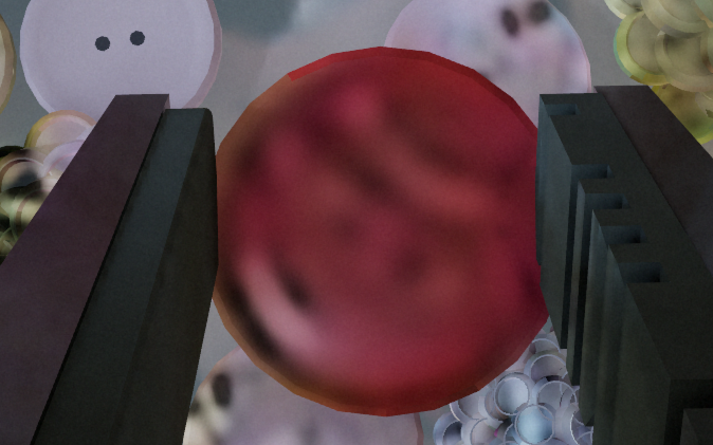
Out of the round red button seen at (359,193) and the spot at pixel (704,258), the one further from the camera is the round red button seen at (359,193).
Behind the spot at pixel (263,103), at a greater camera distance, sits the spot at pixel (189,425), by 4.7cm.
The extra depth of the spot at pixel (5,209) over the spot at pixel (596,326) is 6.1cm.
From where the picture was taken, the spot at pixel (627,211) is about 6.2cm away.
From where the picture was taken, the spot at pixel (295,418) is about 12.8cm away.
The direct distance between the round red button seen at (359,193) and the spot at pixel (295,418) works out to 5.2cm.
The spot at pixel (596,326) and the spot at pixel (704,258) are 0.8cm apart.
